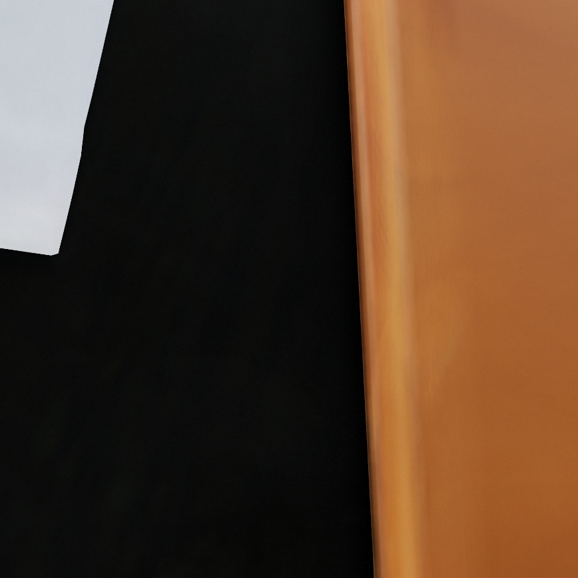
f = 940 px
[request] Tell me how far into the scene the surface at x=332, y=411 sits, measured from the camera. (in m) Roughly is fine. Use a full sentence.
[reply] From the lens, the surface at x=332, y=411 is about 0.25 m away.
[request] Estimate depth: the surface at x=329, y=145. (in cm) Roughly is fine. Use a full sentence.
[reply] Measured from the camera, the surface at x=329, y=145 is 26 cm away.
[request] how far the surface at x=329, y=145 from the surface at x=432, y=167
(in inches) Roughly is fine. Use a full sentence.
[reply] From the surface at x=329, y=145 to the surface at x=432, y=167 it is 1 in.
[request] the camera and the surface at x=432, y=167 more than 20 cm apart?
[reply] yes
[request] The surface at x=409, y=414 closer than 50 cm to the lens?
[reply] yes
